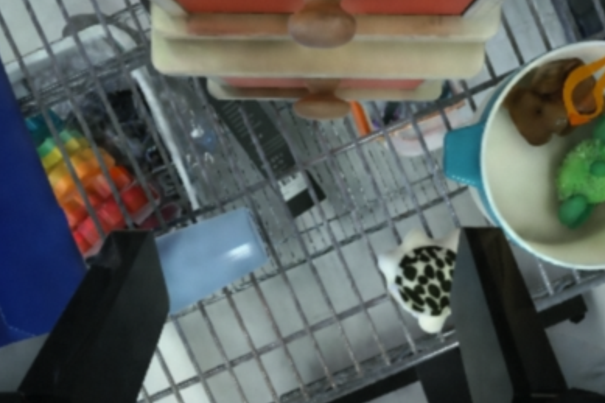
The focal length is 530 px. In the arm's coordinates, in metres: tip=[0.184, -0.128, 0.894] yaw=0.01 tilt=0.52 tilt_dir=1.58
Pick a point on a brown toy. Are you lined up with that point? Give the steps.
Brown toy: at (551, 106)
Spot straight below the gripper: (335, 166)
Offset right in the image ≈ 0.132 m
Offset up in the image ≈ 0.049 m
Image right, in the arm's axes = (cos(yaw), sin(yaw)) = (cos(0.01), sin(0.01)) = (1.000, 0.010)
Image up, in the arm's axes = (-sin(yaw), cos(yaw)) = (-0.010, 1.000)
Move = offset right * image right + offset up * image up = 0.132 * (1.000, 0.010) + 0.049 * (-0.010, 1.000) = (0.132, 0.050) m
Goal = tip + move = (0.184, -0.128) + (0.132, 0.050) = (0.316, -0.078) m
Length of the move = sqrt(0.132^2 + 0.050^2) = 0.141 m
Lined up (within 0.02 m)? 0.141 >= 0.02, so no
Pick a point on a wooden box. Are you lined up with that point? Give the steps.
Wooden box: at (302, 80)
Spot straight below the gripper: (335, 166)
Offset right in the image ≈ -0.015 m
Offset up in the image ≈ 0.062 m
Image right, in the arm's axes = (cos(yaw), sin(yaw)) = (cos(0.01), sin(0.01)) = (1.000, 0.010)
Image up, in the arm's axes = (-sin(yaw), cos(yaw)) = (-0.010, 1.000)
Move = offset right * image right + offset up * image up = -0.015 * (1.000, 0.010) + 0.062 * (-0.010, 1.000) = (-0.016, 0.062) m
Goal = tip + move = (0.184, -0.128) + (-0.016, 0.062) = (0.168, -0.066) m
Length of the move = sqrt((-0.016)^2 + 0.062^2) = 0.064 m
Lined up (within 0.02 m)? 0.064 >= 0.02, so no
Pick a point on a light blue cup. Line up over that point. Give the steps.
Light blue cup: at (220, 265)
Spot straight below the gripper: (335, 166)
Offset right in the image ≈ -0.064 m
Offset up in the image ≈ -0.045 m
Image right, in the arm's axes = (cos(yaw), sin(yaw)) = (cos(0.01), sin(0.01)) = (1.000, 0.010)
Image up, in the arm's axes = (-sin(yaw), cos(yaw)) = (-0.010, 1.000)
Move = offset right * image right + offset up * image up = -0.064 * (1.000, 0.010) + (-0.045) * (-0.010, 1.000) = (-0.064, -0.046) m
Goal = tip + move = (0.184, -0.128) + (-0.064, -0.046) = (0.120, -0.174) m
Length of the move = sqrt((-0.064)^2 + (-0.046)^2) = 0.079 m
Lined up before moving (within 0.02 m)? 0.079 >= 0.02, so no
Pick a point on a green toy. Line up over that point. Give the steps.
Green toy: at (584, 192)
Spot straight below the gripper: (335, 166)
Offset right in the image ≈ 0.157 m
Offset up in the image ≈ -0.004 m
Image right, in the arm's axes = (cos(yaw), sin(yaw)) = (cos(0.01), sin(0.01)) = (1.000, 0.010)
Image up, in the arm's axes = (-sin(yaw), cos(yaw)) = (-0.010, 1.000)
Move = offset right * image right + offset up * image up = 0.157 * (1.000, 0.010) + (-0.004) * (-0.010, 1.000) = (0.157, -0.002) m
Goal = tip + move = (0.184, -0.128) + (0.157, -0.002) = (0.341, -0.130) m
Length of the move = sqrt(0.157^2 + (-0.002)^2) = 0.157 m
Lined up before moving (within 0.02 m)? 0.157 >= 0.02, so no
